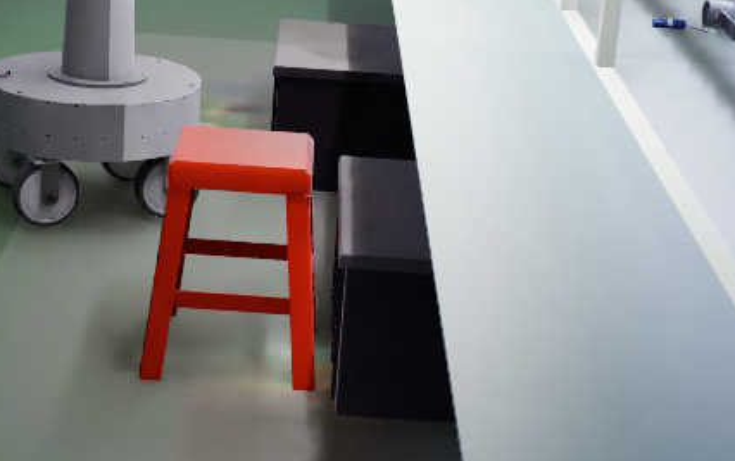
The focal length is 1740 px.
<question>Depth to the point at [361, 113], please.
[a] 105 cm [b] 50 cm [c] 460 cm [d] 220 cm</question>
<answer>c</answer>
<question>Depth to the red stool at [194, 151], please.
[a] 725 cm [b] 340 cm [c] 3301 cm [d] 1547 cm</question>
<answer>b</answer>
<question>Depth to the point at [734, 57], please.
[a] 313 cm [b] 179 cm</question>
<answer>a</answer>
<question>Depth to the point at [563, 101], please.
[a] 175 cm [b] 273 cm [c] 71 cm [d] 112 cm</question>
<answer>b</answer>
